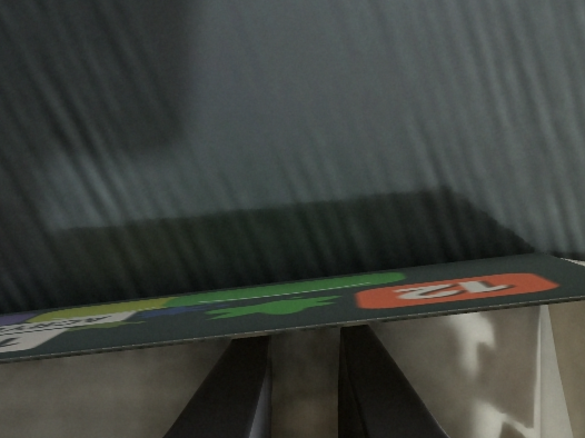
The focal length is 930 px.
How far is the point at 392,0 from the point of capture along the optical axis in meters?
0.102

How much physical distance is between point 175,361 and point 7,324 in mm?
24

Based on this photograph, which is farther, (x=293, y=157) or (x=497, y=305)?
(x=293, y=157)

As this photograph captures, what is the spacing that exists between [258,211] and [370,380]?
0.094ft

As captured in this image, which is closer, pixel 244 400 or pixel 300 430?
pixel 244 400

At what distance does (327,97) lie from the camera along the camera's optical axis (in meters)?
0.107

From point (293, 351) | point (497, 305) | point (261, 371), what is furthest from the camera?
point (293, 351)

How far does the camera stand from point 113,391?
0.401 feet

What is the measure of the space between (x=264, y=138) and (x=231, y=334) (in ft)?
0.125

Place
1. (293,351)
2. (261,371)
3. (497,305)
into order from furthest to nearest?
1. (293,351)
2. (261,371)
3. (497,305)

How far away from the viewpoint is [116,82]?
10.6 cm

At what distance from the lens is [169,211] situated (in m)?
0.113

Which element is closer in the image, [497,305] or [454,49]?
[497,305]

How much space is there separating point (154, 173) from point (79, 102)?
1.2cm

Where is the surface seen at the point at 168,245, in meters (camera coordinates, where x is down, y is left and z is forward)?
(0.003, 0.015, 0.115)

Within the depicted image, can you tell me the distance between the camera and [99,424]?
125 mm

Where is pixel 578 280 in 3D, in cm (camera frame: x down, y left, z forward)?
(0.6, -2.6, 8.4)

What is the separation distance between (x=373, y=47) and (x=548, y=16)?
2.0 centimetres

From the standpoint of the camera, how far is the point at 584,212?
0.374ft

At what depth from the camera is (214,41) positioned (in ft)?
0.342

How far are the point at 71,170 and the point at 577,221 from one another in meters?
0.062

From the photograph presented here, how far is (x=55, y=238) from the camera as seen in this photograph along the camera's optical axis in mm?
114

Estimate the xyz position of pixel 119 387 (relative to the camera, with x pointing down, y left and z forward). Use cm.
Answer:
(2.2, 2.3, 12.2)
